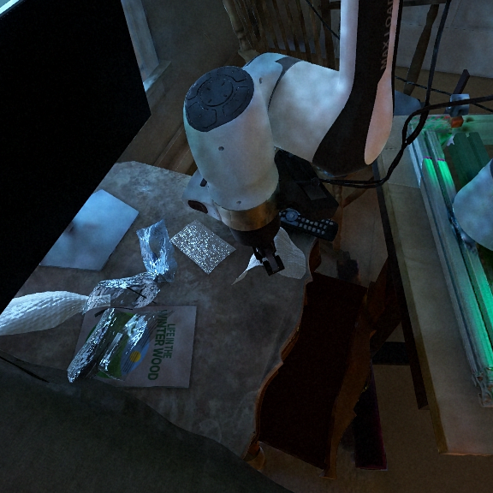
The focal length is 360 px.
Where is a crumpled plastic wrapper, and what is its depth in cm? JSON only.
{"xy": [157, 240], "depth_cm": 77.9}
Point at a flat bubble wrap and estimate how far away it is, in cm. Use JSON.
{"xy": [207, 248], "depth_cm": 77.9}
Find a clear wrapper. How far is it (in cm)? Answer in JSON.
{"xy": [129, 349], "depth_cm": 62.6}
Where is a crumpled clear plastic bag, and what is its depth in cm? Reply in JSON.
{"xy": [115, 319], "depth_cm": 66.4}
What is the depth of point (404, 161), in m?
0.68
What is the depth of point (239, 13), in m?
1.83
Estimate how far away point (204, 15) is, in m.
1.51
